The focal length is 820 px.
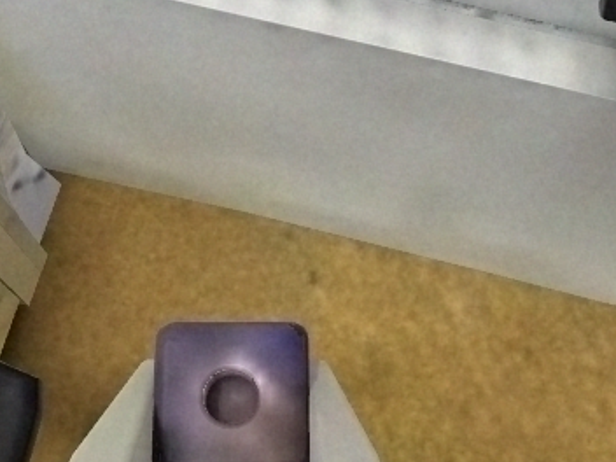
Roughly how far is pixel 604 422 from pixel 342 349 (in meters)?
0.17

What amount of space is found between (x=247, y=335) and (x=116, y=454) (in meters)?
0.04

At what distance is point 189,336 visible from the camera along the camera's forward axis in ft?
0.58

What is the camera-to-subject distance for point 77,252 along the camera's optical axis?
53.2 cm

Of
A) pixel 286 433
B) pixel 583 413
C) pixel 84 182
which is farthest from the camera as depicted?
pixel 84 182

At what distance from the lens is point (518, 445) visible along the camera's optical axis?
1.632 ft

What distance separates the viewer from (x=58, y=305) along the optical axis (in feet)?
1.70

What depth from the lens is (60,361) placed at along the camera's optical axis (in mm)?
506

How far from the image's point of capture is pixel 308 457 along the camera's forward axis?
0.17 meters

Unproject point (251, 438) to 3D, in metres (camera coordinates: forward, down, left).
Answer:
(0.170, 0.044, 0.012)

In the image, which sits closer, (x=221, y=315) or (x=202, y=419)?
(x=202, y=419)

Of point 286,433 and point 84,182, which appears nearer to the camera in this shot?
point 286,433

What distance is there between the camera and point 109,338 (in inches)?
20.18

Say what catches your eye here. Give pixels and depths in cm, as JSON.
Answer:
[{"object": "purple block", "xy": [202, 424], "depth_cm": 17.1}]

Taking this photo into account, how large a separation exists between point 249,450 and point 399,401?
13.67 inches

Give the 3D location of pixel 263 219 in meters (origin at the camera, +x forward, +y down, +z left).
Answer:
(0.544, -0.007, 0.030)

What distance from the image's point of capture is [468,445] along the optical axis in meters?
0.50

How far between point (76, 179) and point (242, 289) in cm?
13.7
